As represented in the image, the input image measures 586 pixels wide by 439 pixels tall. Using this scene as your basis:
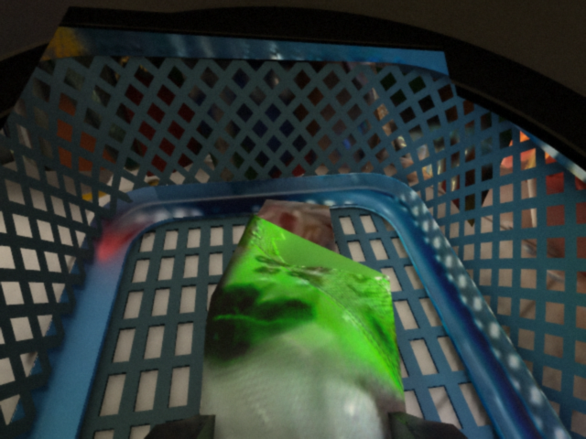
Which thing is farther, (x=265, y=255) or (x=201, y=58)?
(x=201, y=58)

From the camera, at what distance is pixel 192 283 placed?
0.240 m

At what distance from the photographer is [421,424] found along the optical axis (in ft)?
0.313

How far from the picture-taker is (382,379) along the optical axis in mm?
116

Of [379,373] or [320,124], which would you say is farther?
[320,124]

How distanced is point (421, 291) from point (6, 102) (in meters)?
0.247

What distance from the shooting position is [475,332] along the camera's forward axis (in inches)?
8.22

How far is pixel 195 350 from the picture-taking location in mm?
205

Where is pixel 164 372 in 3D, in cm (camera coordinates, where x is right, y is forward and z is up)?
(-6.8, 19.6, -8.1)

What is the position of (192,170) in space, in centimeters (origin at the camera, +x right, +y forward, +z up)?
(-7.7, 28.7, 3.8)

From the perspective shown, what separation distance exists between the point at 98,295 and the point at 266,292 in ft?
0.478

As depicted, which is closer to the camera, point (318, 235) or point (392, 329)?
point (392, 329)

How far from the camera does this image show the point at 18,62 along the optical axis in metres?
0.015

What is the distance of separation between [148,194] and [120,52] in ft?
0.328

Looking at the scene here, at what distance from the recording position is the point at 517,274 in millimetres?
201

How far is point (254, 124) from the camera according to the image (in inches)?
10.94

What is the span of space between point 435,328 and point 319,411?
5.21 inches
